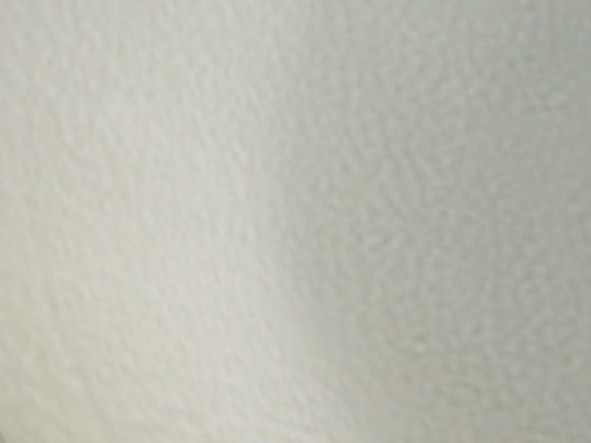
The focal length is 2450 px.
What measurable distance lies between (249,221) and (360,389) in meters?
0.021

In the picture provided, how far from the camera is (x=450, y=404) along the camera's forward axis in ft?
0.867

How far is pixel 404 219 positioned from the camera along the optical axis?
10.72 inches

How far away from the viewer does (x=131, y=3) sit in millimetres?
253

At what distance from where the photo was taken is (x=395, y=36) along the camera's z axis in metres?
0.277

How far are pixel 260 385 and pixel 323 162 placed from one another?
0.031 meters

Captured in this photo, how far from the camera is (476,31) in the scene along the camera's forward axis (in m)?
0.280

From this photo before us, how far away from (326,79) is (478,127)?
19mm

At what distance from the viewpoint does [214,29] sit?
26.2 cm

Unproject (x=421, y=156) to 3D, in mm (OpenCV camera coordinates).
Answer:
(14, -7, 275)

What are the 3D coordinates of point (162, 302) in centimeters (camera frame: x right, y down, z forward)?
(-1.3, 0.8, 24.6)

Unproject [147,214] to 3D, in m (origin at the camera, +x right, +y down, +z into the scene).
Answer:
(-0.015, -0.001, 0.249)

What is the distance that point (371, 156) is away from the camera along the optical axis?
273mm

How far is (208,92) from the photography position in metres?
0.261

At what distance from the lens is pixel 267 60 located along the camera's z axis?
0.268 m
